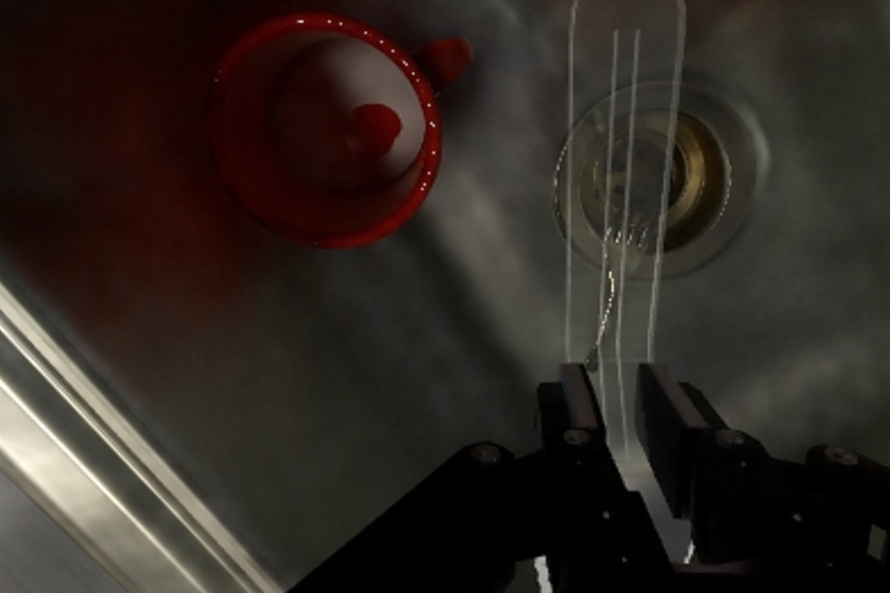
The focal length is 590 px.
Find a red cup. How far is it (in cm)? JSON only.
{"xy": [336, 225], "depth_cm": 25.7}
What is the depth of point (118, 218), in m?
0.18
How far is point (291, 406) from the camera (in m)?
0.22
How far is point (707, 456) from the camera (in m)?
0.11
